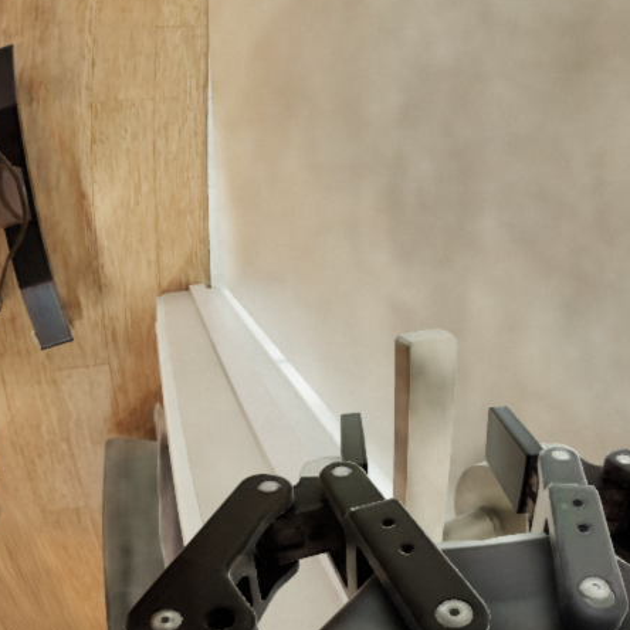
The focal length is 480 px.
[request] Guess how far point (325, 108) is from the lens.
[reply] 376 millimetres
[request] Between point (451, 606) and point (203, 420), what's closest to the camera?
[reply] Point (451, 606)
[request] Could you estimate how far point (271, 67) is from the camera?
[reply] 505 millimetres
